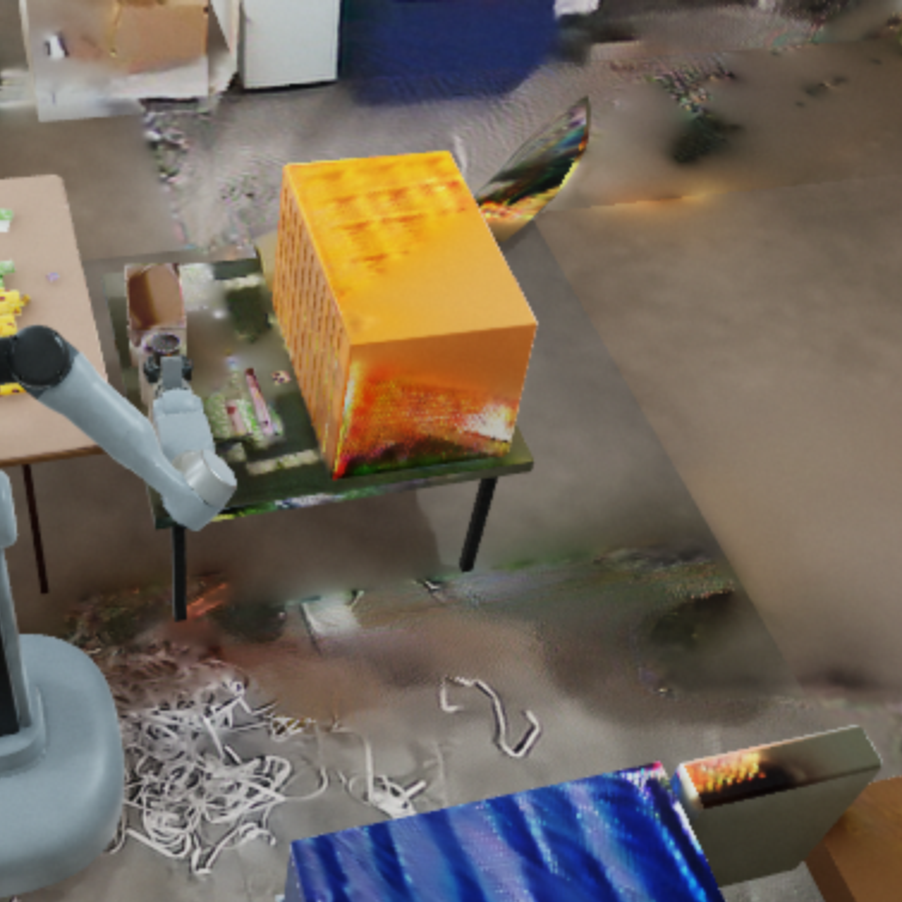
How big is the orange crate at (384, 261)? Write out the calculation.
Real span ~ 76.8 cm
Edge pixels: (383, 155), (426, 466)
Apparent span = sqrt((426 - 383)**2 + (466 - 155)**2) = 314 px
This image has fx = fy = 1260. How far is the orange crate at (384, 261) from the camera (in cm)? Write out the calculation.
Distance from the camera = focal length * real span / apparent span = 1260 * 76.8 / 314 = 308.2 cm
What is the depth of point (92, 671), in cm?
286.4
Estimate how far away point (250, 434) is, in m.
3.005
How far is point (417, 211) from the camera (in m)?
2.948
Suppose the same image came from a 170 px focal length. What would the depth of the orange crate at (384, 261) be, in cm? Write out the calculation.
Distance from the camera = focal length * real span / apparent span = 170 * 76.8 / 314 = 41.6 cm
